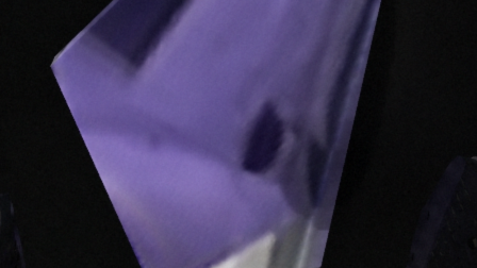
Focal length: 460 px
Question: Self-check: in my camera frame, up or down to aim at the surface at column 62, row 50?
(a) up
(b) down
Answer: a

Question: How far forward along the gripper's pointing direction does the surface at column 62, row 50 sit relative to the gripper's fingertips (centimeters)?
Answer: 0.6cm

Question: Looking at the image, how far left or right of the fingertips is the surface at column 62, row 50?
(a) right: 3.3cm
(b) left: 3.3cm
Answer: b

